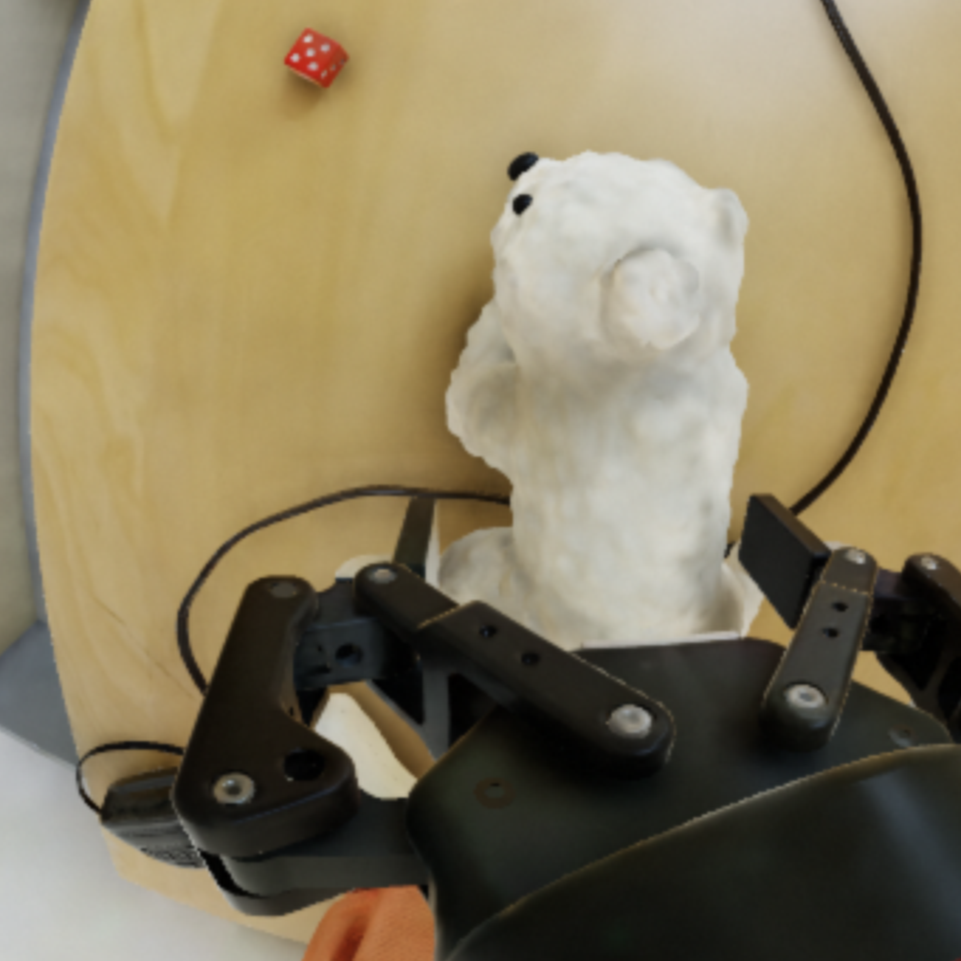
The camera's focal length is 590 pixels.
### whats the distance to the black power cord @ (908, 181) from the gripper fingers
about 177 mm

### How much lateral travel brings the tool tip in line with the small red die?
left: 86 mm

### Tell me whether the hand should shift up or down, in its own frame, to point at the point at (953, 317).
up

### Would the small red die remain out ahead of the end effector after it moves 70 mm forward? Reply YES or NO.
NO

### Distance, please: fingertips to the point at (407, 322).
about 87 mm

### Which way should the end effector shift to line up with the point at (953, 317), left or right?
right

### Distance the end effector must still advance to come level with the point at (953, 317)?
about 39 mm

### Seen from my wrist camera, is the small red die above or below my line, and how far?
up: 137 mm

